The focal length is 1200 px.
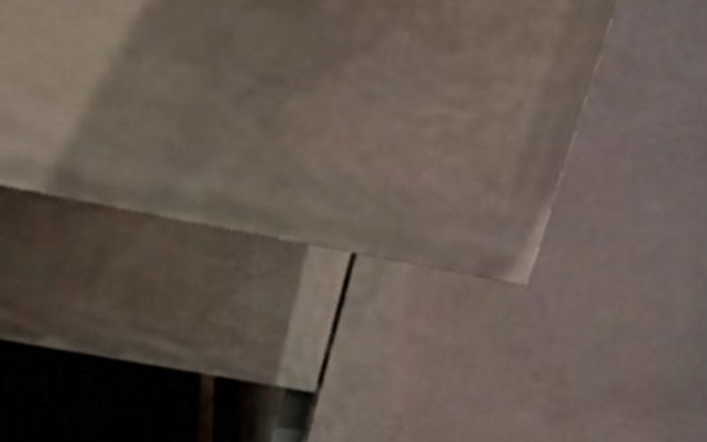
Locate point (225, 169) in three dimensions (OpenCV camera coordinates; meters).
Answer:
(-0.042, -0.017, 0.391)

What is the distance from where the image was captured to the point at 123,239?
757 mm

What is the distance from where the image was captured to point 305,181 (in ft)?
1.297

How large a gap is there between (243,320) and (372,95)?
0.419 meters

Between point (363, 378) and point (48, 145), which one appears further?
point (363, 378)

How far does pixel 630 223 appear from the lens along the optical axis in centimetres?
78.4

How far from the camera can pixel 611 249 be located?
0.790 m

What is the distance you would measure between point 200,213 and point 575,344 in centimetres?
47.1

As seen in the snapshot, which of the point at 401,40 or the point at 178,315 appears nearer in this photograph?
the point at 401,40

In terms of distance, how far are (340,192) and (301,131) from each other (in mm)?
25

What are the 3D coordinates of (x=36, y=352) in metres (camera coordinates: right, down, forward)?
(-0.307, 0.128, 1.166)

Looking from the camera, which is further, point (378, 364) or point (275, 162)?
point (378, 364)

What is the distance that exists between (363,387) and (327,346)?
37mm

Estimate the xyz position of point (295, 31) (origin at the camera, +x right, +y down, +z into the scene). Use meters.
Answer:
(-0.018, -0.059, 0.377)

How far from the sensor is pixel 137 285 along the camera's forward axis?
0.769 metres

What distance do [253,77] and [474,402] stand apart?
1.598 ft

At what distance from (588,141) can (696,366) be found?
187 mm

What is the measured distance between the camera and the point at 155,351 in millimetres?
787

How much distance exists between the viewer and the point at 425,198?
401 millimetres

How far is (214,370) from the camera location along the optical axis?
0.796 m

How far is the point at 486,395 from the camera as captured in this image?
32.35 inches
